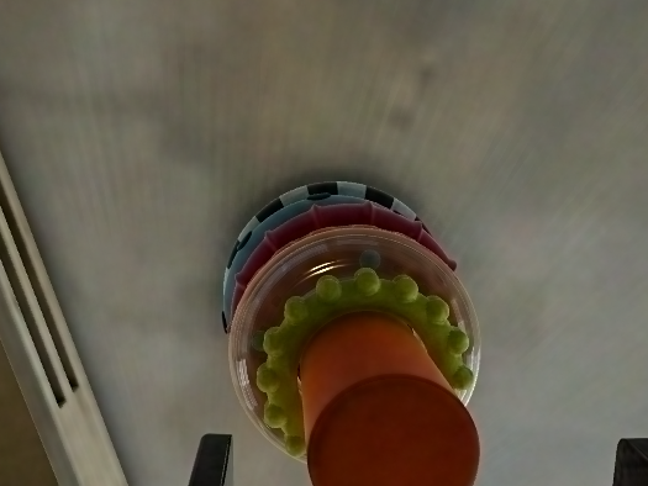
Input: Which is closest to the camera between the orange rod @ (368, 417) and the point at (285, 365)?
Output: the orange rod @ (368, 417)
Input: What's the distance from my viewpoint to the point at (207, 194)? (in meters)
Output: 0.334 m
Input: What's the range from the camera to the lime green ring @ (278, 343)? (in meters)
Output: 0.206 m
